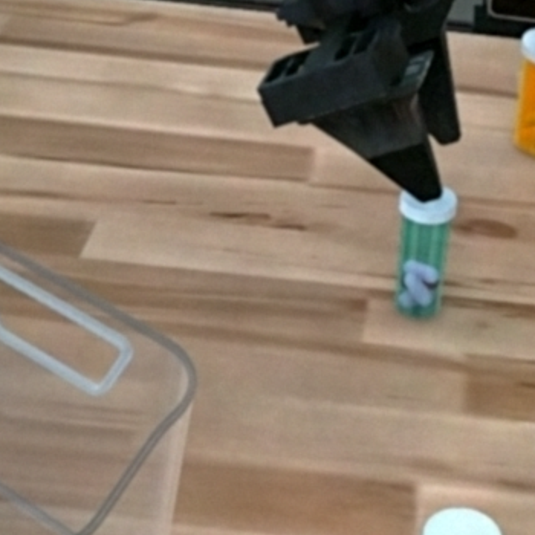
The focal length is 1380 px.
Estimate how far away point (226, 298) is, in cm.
65.9
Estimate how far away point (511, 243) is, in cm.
72.7
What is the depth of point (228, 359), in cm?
61.9
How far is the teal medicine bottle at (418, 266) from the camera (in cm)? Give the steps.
True size ≈ 2.2 cm
Edge pixels: (397, 264), (444, 269)
Size in pixels = √((444 - 397)² + (269 - 264)²) = 47 px
Depth = focal length × true size / size in pixels = 1380 × 2.2 / 47 = 64.6 cm
